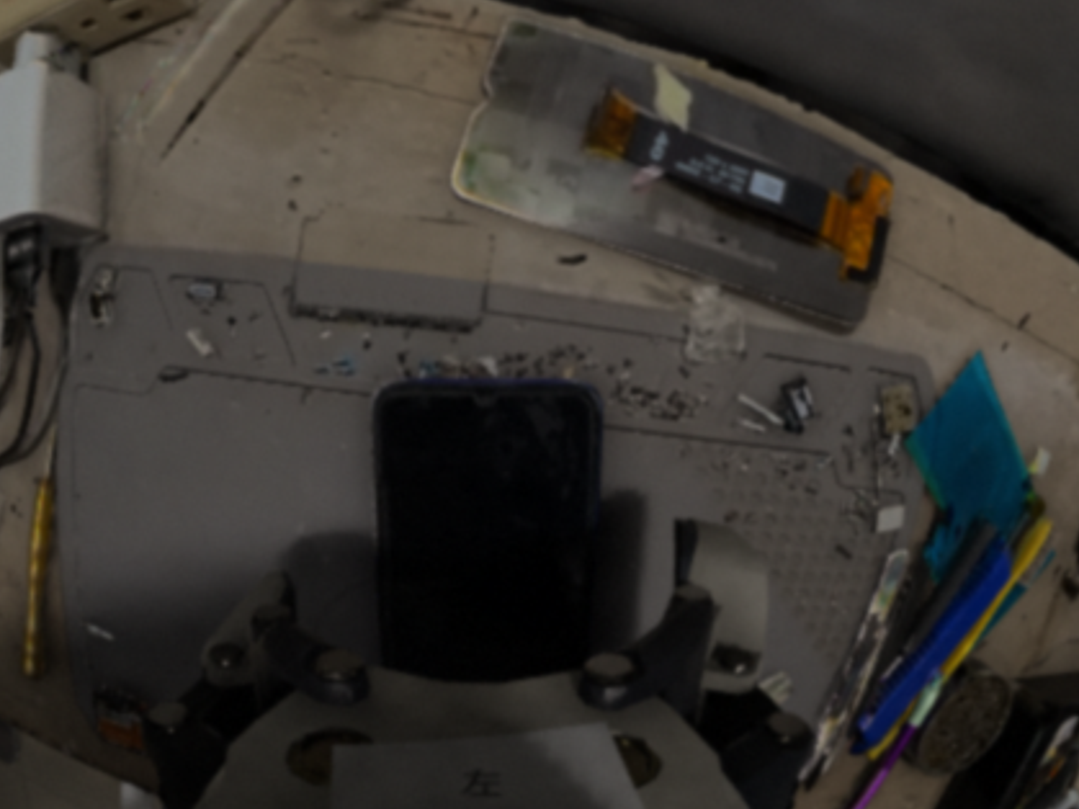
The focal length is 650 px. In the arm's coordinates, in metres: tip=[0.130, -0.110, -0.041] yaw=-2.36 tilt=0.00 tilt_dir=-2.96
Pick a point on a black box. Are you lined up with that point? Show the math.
Black box: at (990, 802)
Going straight down, the gripper lands at: (480, 545)
Offset right in the picture ≈ 0.259 m
Offset up in the picture ≈ -0.159 m
Picture right, in the arm's axes = (cos(yaw), sin(yaw)) = (cos(-2.36), sin(-2.36)) = (-0.710, -0.704)
Picture up, in the arm's axes = (-sin(yaw), cos(yaw)) = (0.704, -0.710)
Move = offset right * picture right + offset up * picture up = 0.259 * (-0.710, -0.704) + (-0.159) * (0.704, -0.710) = (-0.296, -0.069) m
New position = tip + move = (0.130, -0.110) + (-0.296, -0.069) = (-0.166, -0.179) m
Length of the move = sqrt((-0.296)^2 + (-0.069)^2) = 0.304 m
Lined up (within 0.02 m)? 0.304 >= 0.02, so no
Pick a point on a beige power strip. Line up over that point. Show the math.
Beige power strip: at (109, 11)
Going straight down, the gripper lands at: (480, 545)
Offset right in the picture ≈ -0.136 m
Offset up in the picture ≈ 0.194 m
Picture right, in the arm's axes = (cos(yaw), sin(yaw)) = (cos(-2.36), sin(-2.36)) = (-0.710, -0.704)
Picture up, in the arm's axes = (-sin(yaw), cos(yaw)) = (0.704, -0.710)
Move = offset right * picture right + offset up * picture up = -0.136 * (-0.710, -0.704) + 0.194 * (0.704, -0.710) = (0.233, -0.042) m
New position = tip + move = (0.130, -0.110) + (0.233, -0.042) = (0.363, -0.152) m
Length of the move = sqrt(0.233^2 + (-0.042)^2) = 0.237 m
Already lined up (within 0.02 m)? 0.237 >= 0.02, so no
